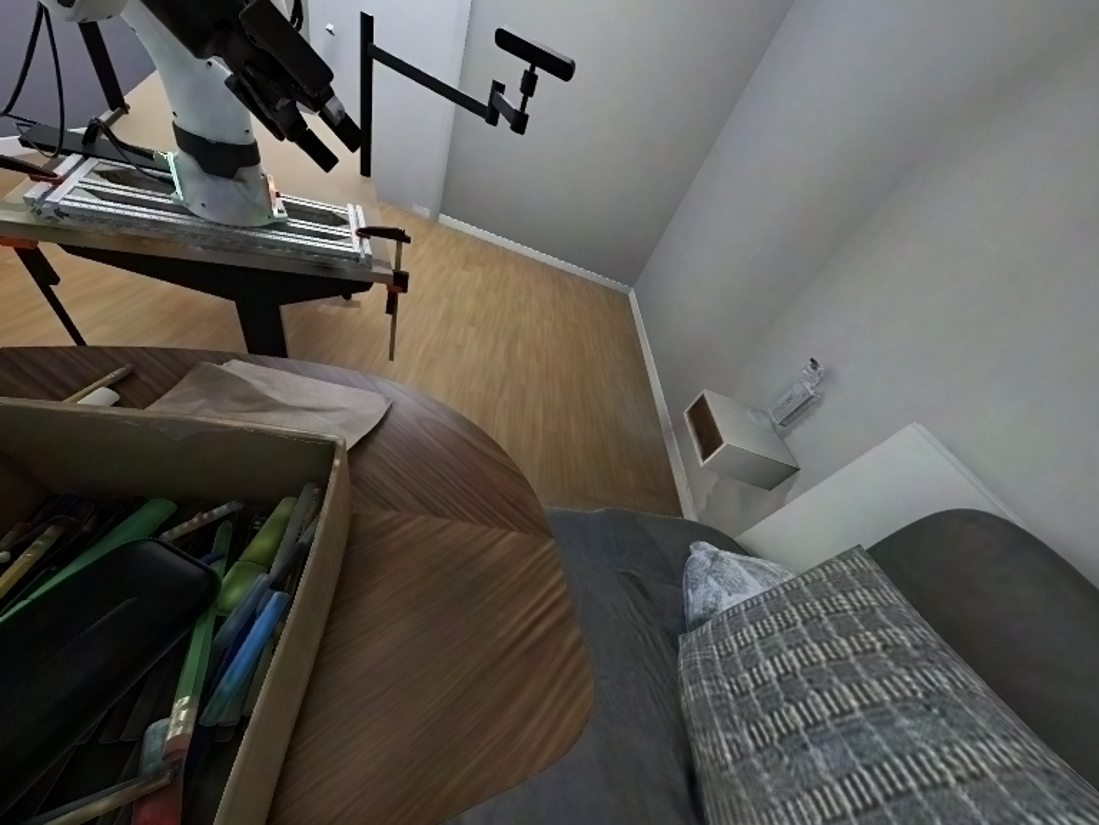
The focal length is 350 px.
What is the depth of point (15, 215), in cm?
59.4
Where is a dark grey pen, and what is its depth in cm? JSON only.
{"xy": [305, 542], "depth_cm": 24.1}
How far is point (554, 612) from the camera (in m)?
0.34
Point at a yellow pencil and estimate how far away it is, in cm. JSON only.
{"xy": [15, 572], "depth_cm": 19.4}
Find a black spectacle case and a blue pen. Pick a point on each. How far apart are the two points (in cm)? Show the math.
Black spectacle case: pixel (80, 632), depth: about 16.6 cm
Blue pen: pixel (235, 681), depth: about 18.9 cm
Gap across the image: about 6.6 cm
Depth gap = 18.9 - 16.6 = 2.3 cm
Distance = sqrt(gap across the image^2 + depth gap^2) = sqrt(6.6^2 + 2.3^2) = 7.0 cm
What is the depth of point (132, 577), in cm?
18.5
